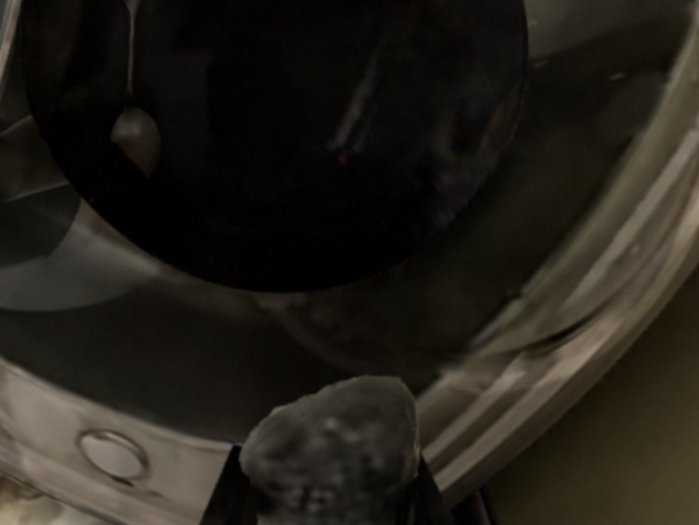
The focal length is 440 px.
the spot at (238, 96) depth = 0.22 m
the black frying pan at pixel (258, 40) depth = 0.20 m
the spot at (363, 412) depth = 0.09 m
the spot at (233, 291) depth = 0.29 m
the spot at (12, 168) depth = 0.18 m
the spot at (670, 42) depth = 0.13 m
